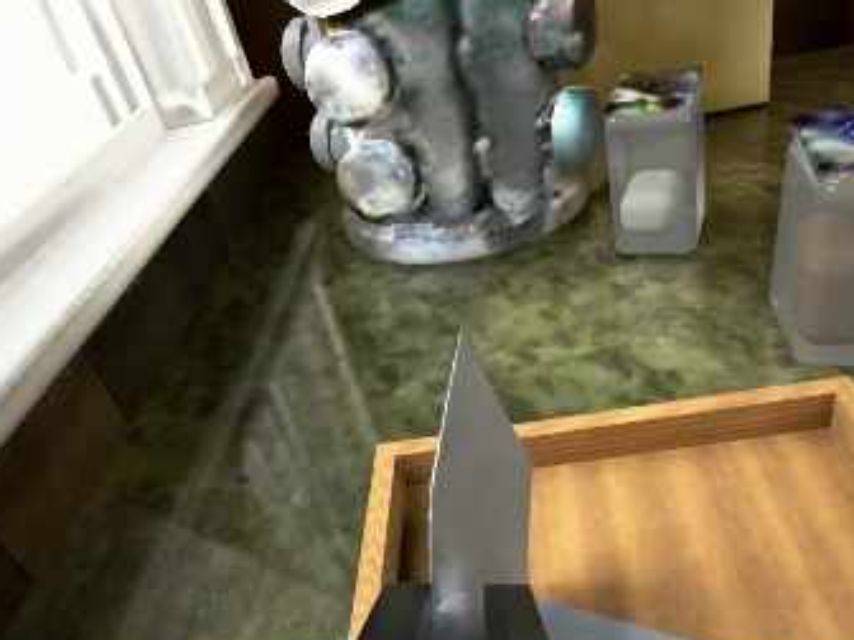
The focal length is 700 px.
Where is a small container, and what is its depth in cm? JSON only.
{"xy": [672, 206], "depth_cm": 38.2}
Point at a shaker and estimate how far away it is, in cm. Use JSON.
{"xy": [850, 306], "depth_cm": 28.0}
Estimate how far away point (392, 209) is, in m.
0.41
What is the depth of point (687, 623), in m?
0.21
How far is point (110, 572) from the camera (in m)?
0.28
